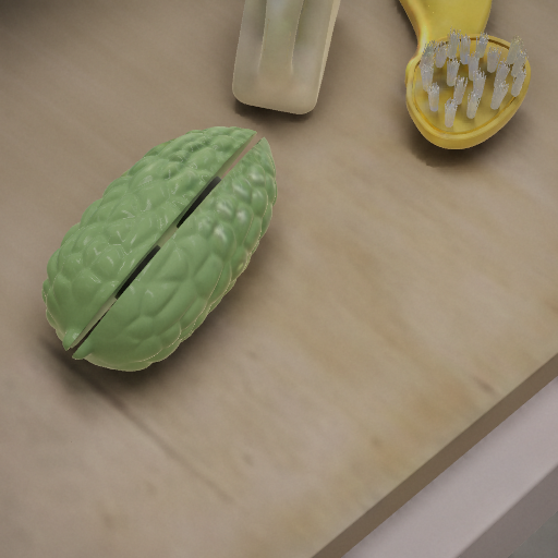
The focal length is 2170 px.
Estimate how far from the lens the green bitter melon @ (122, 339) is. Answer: 565 mm
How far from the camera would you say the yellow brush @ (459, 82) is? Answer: 637 mm
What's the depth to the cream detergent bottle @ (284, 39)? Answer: 632 mm
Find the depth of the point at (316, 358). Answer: 597 mm
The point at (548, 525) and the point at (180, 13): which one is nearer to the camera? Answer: The point at (180, 13)
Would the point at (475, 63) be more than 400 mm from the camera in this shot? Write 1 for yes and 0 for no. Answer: 1
